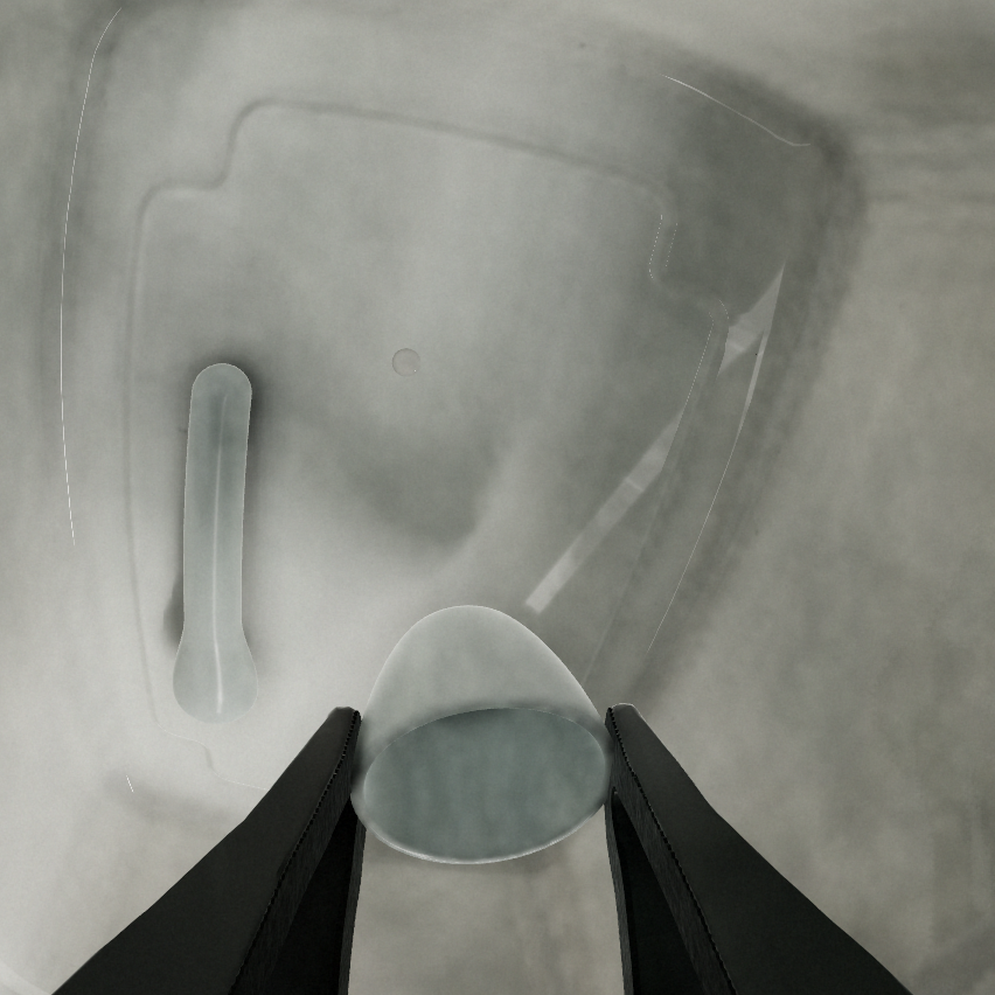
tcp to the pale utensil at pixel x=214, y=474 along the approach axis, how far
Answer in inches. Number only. 1.6
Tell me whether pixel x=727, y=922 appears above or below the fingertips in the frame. below
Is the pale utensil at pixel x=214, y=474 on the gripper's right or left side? left
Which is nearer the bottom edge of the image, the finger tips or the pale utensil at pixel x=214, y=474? the finger tips
